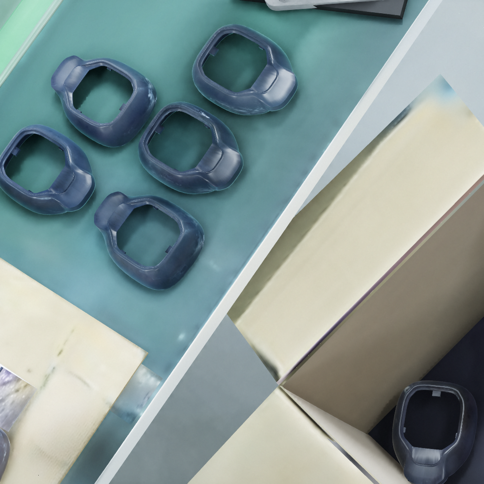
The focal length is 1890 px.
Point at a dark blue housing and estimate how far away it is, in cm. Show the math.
Pixel: (69, 195)
Edges: (24, 207), (70, 139)
Size in pixels = √((70 - 24)² + (207 - 139)²) = 82 px
Physical size ≈ 8.9 cm
Depth = focal length × physical size / size in pixels = 1890 × 8.9 / 82 = 205.1 cm
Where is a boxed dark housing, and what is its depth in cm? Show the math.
Pixel: (416, 461)
Edges: (392, 432), (475, 432)
Size in pixels = 475 - 392 = 83 px
Physical size ≈ 9.0 cm
Depth = focal length × physical size / size in pixels = 1890 × 9.0 / 83 = 204.9 cm
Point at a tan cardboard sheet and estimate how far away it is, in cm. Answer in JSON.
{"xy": [72, 343], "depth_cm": 199.0}
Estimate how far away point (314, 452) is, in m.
1.84
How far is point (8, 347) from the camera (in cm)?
201.4
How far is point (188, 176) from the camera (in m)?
1.98
